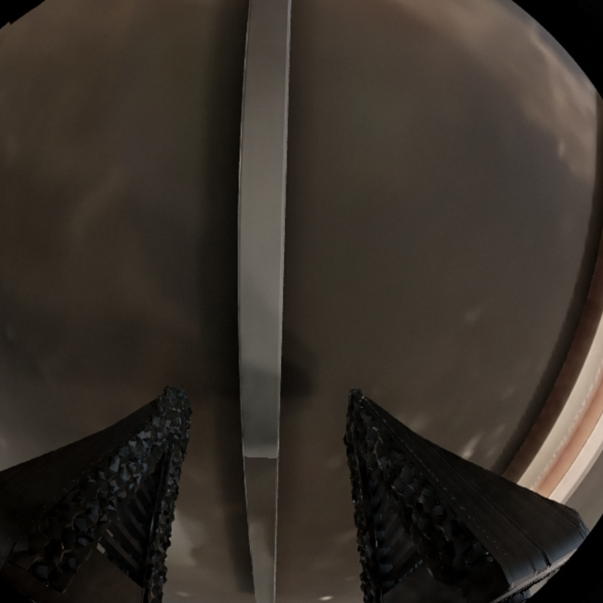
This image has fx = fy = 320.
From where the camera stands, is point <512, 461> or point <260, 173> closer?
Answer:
Point <260, 173>
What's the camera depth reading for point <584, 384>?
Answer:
About 10.8 cm
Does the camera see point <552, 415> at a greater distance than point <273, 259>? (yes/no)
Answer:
Yes
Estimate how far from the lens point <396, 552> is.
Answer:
About 5.7 cm
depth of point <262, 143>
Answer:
About 7.5 cm
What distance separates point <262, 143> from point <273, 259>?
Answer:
About 3.2 cm
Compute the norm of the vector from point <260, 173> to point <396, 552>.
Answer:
About 10.2 cm
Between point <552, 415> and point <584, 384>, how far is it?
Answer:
About 2.3 cm
